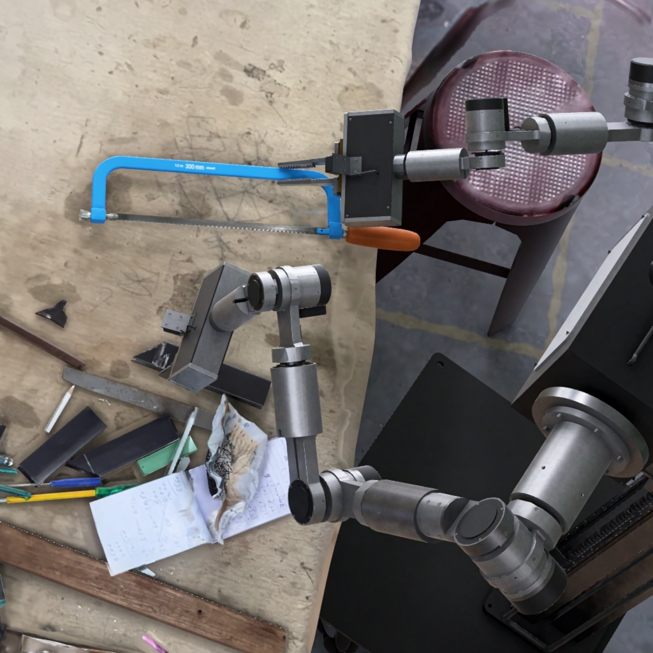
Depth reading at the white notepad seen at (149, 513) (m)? 3.27 metres
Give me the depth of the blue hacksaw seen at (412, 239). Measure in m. 3.48 metres
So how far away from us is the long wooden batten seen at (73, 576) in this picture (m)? 3.23 metres
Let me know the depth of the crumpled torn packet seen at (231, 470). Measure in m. 3.32 metres
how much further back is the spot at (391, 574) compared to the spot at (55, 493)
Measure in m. 0.60 metres
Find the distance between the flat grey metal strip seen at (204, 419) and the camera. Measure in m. 3.36 metres
